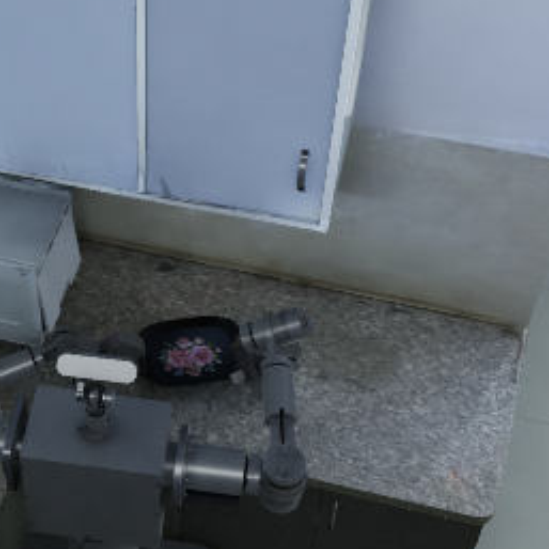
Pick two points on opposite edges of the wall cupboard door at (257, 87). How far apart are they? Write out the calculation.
Real size ≈ 38.2 cm
Edge pixels: (147, 72), (337, 99)
Size in the image = √((337 − 147)² + (99 − 72)²) = 192 px
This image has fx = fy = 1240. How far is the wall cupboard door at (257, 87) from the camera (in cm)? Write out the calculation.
Distance = focal length × real size / size in the image = 1240 × 38.2 / 192 = 246.7 cm
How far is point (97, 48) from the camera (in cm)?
248.4
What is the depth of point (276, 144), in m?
2.547
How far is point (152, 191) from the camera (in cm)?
273.9
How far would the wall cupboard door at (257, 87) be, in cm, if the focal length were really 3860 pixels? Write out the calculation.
Distance = focal length × real size / size in the image = 3860 × 38.2 / 192 = 768.0 cm
